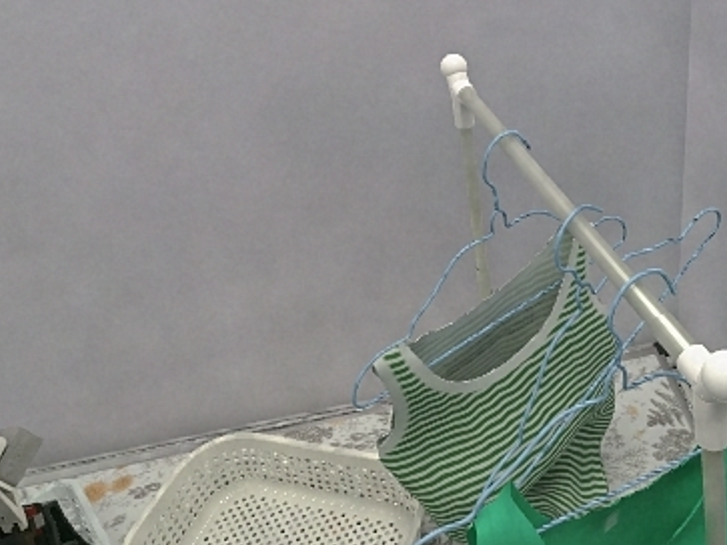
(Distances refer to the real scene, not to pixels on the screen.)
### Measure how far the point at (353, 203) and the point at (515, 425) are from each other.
37.5 centimetres

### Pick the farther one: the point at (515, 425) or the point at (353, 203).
the point at (353, 203)

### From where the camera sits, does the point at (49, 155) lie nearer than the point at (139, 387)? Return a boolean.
true

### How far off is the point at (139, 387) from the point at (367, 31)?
65.3 centimetres

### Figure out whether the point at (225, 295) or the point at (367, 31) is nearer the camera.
the point at (367, 31)

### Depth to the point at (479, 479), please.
85.1 centimetres

